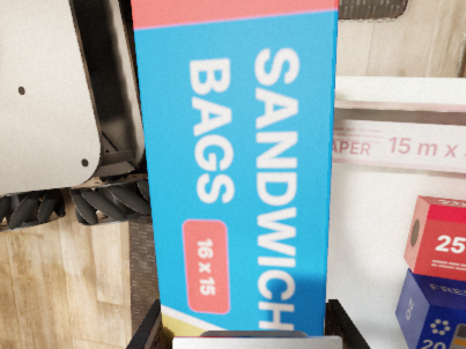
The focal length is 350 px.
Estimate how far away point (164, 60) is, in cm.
11.1
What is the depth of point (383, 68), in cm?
65.8
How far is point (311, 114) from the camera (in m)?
0.106
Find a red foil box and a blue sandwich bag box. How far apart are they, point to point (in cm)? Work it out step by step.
Red foil box: at (441, 234), depth ≈ 30.7 cm
Blue sandwich bag box: at (272, 73), depth ≈ 10.5 cm
Gap in the image plane ≈ 17.6 cm
Depth gap = 30.7 - 10.5 = 20.2 cm
Total distance = √(gap in the image plane² + depth gap²) = √(17.6² + 20.2²) = 26.8 cm
